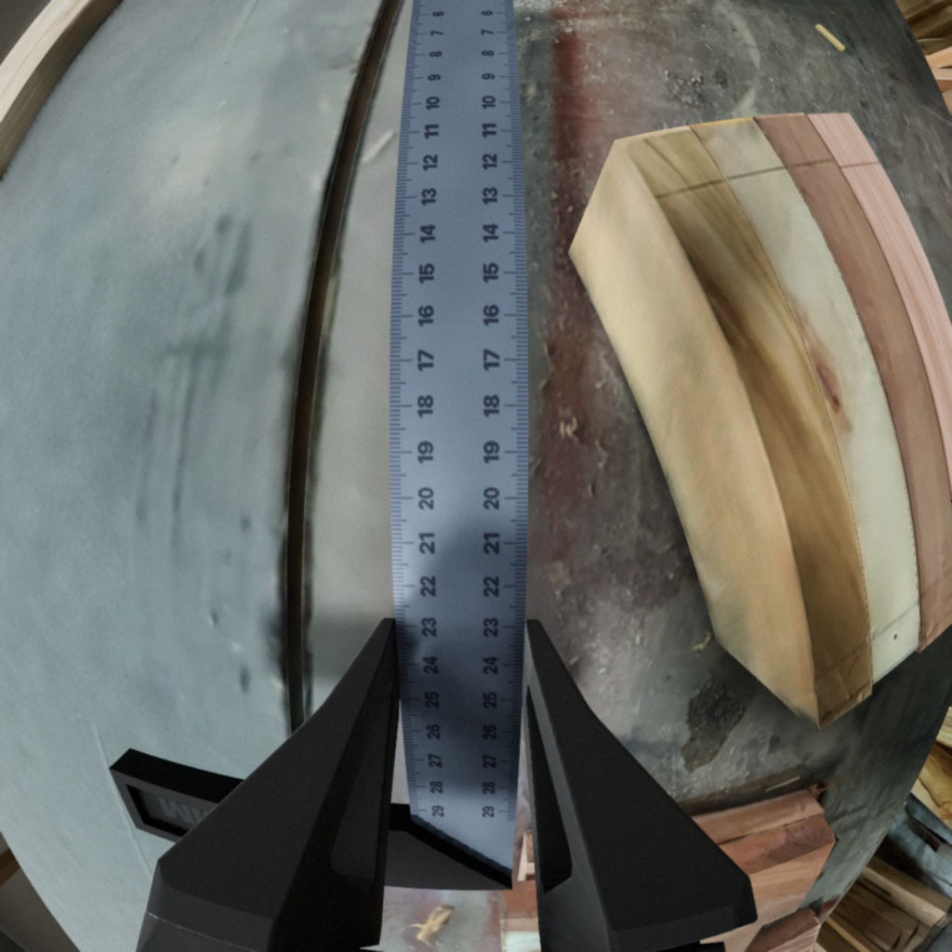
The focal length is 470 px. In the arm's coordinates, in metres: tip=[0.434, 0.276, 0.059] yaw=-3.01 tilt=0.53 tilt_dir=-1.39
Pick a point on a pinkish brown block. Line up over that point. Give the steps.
Pinkish brown block: pixel (895, 225)
Spot straight below the gripper: (471, 559)
Gap right in the picture ≈ 0.135 m
Gap up in the picture ≈ 0.116 m
Picture right, in the arm's axes = (cos(yaw), sin(yaw)) = (cos(-3.01), sin(-3.01)) = (-0.991, -0.131)
Picture up, in the arm's axes = (-sin(yaw), cos(yaw)) = (0.131, -0.991)
Move = gap right × picture right + gap up × picture up = 0.135 × (-0.991, -0.131) + 0.116 × (0.131, -0.991) = (-0.119, -0.133) m
New position = tip + move = (0.434, 0.276) + (-0.119, -0.133) = (0.315, 0.143) m
Distance to move = √((-0.119)² + (-0.133)²) = 0.178 m
Lined up to begin with (within 0.02 m)? 0.178 ≥ 0.02, so no
